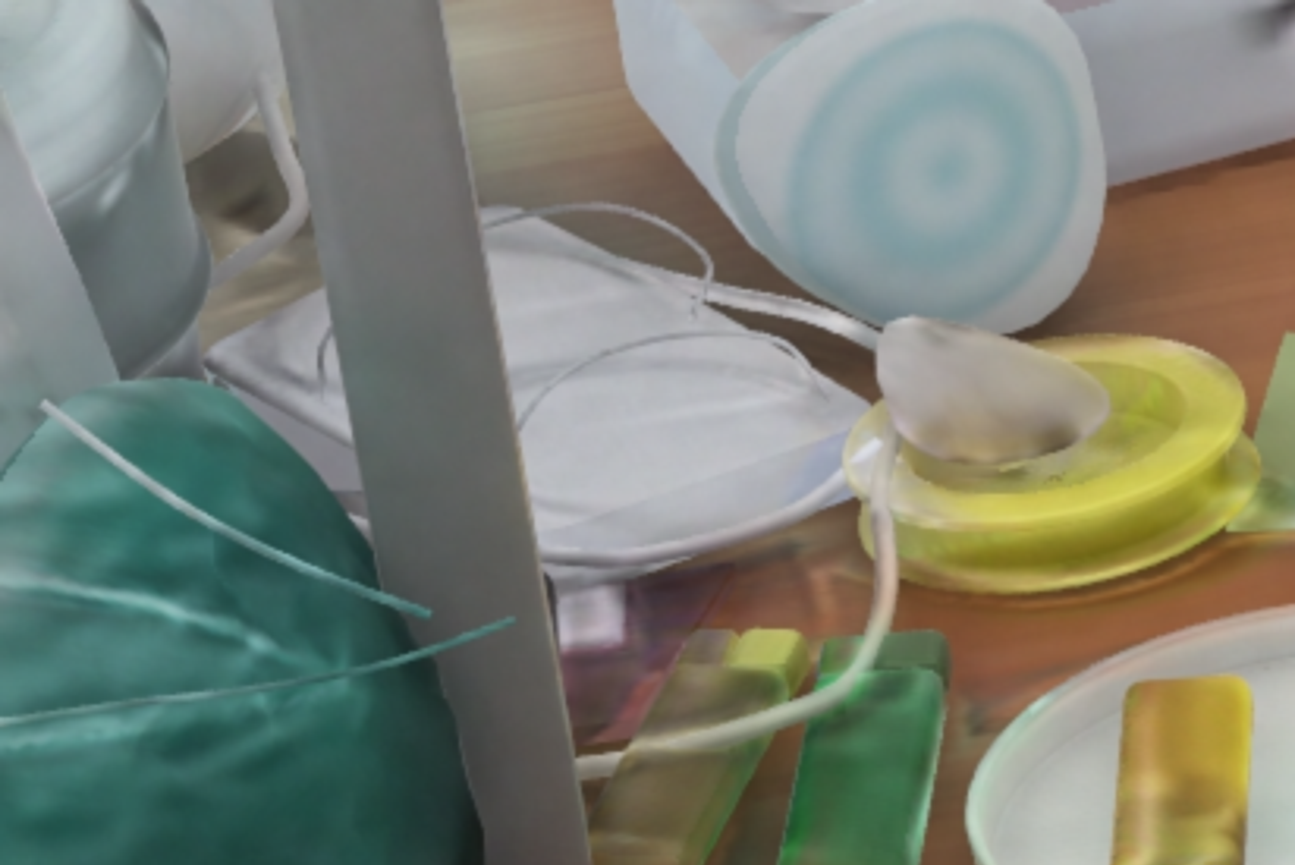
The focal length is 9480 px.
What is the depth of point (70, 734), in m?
1.480
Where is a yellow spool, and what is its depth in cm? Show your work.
Location: (1098, 492)
Edges: (845, 445), (1256, 482)
Size in the image = √((1256 − 845)² + (482 − 445)²) = 413 px
Real size ≈ 7.2 cm
Depth = focal length × real size / size in the image = 9480 × 7.2 / 413 = 165.3 cm
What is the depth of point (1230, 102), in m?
1.754
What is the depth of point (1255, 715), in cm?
157.3
